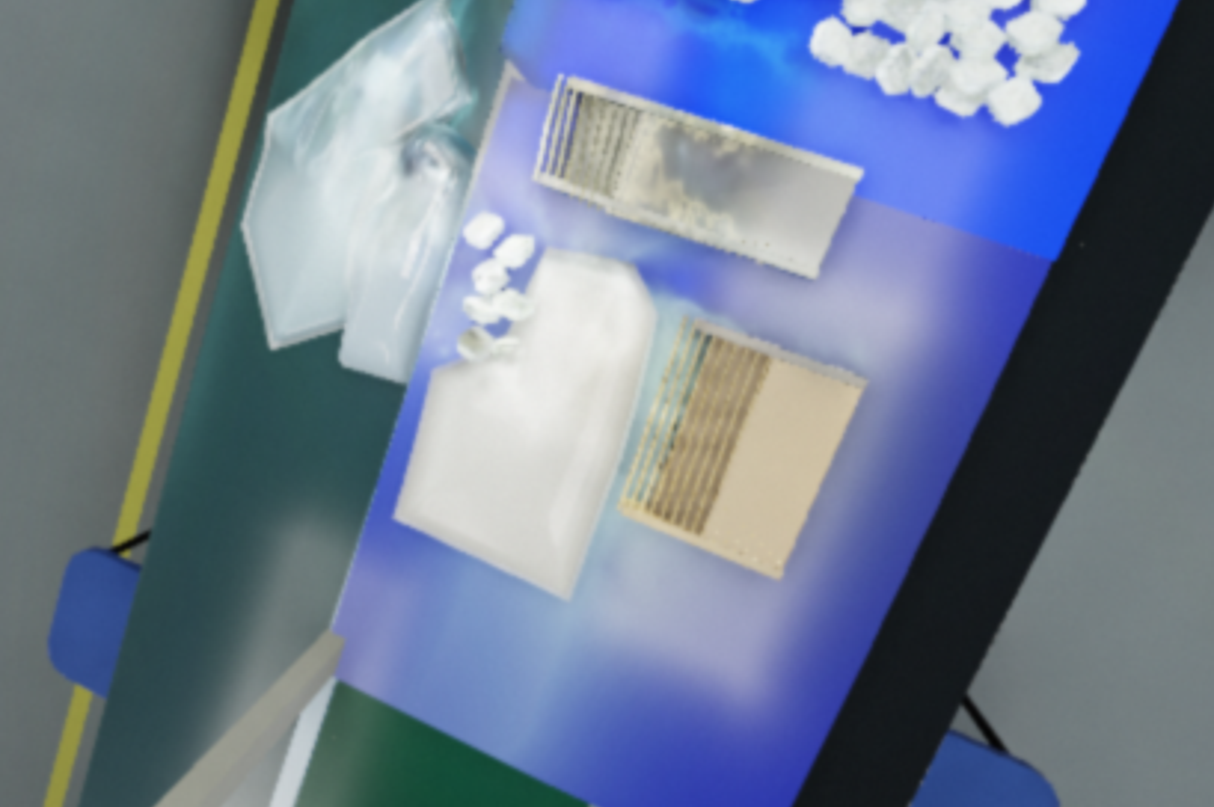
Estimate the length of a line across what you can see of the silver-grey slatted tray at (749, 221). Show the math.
Physical span ≈ 13.6 cm
Edge pixels: (674, 234), (711, 122)
Span in pixels = √((711 − 674)² + (234 − 122)²) = 118 px
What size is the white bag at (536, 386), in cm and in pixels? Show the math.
Physical span ≈ 43.6 cm
Edge pixels: (474, 556), (586, 252)
Span in pixels = √((586 − 474)² + (556 − 252)²) = 324 px
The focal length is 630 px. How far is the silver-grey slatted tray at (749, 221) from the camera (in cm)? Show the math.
Depth = focal length × physical span / span in pixels = 630 × 13.6 / 118 = 72.6 cm
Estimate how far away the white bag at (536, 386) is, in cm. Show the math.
Depth = focal length × physical span / span in pixels = 630 × 43.6 / 324 = 84.8 cm
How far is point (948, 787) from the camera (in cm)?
106.7
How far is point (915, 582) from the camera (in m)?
0.810
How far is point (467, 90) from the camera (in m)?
0.860
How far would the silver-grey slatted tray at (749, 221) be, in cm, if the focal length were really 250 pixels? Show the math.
Depth = focal length × physical span / span in pixels = 250 × 13.6 / 118 = 28.8 cm
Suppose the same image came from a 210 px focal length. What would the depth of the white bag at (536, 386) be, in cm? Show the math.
Depth = focal length × physical span / span in pixels = 210 × 43.6 / 324 = 28.3 cm
